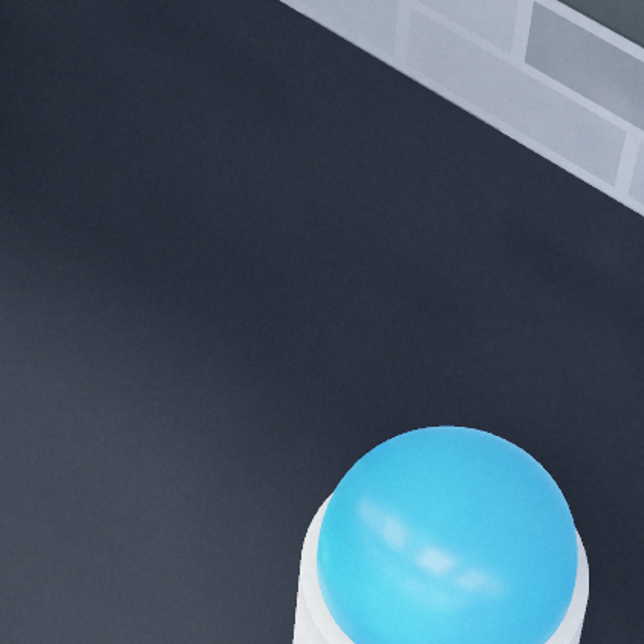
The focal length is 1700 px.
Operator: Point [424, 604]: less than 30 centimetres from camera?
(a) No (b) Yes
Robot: b
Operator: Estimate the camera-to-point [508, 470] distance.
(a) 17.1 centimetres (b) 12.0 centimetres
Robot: a
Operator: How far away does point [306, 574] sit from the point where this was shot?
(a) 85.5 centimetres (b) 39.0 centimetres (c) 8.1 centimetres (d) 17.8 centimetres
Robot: d
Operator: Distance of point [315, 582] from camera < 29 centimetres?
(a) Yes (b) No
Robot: a
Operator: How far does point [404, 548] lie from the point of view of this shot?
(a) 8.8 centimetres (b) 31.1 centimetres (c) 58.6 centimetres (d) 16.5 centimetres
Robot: d
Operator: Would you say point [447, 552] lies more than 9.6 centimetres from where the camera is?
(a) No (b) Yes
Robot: b
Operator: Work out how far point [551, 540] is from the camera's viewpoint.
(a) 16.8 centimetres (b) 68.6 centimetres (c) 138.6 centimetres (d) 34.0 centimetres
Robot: a
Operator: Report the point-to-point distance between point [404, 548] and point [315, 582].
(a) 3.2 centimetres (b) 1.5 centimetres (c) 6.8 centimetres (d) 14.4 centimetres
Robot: b
